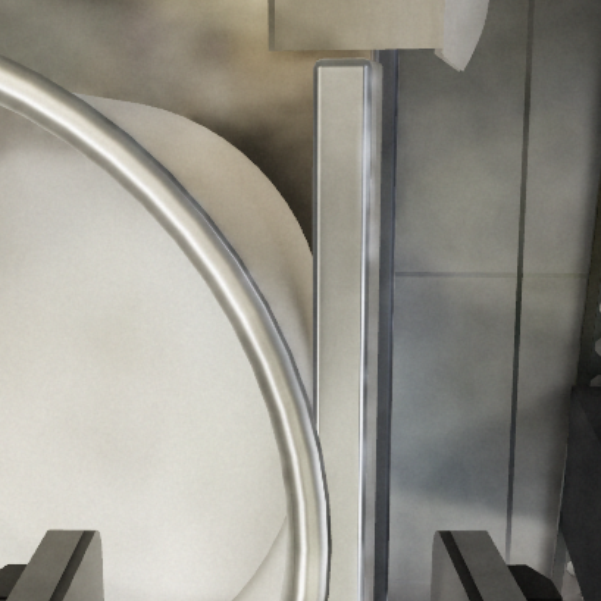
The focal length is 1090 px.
**Question:** Of the spot at 138,52 and the spot at 466,335, which has the smaller depth?
**Answer:** The spot at 138,52

**Question:** Tell me the distance between the camera and the spot at 132,507.
**Answer:** 17.9 cm

**Question:** So how far away from us is the spot at 215,309 in this picture?
**Answer:** 17.2 cm

